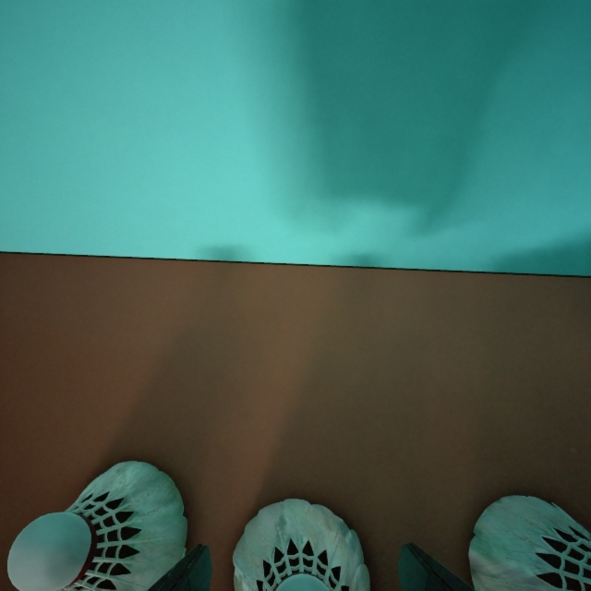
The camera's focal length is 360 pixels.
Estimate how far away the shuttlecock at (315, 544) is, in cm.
16.7
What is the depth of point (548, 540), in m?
0.17
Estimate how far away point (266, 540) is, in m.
0.15
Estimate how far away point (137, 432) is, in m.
0.20
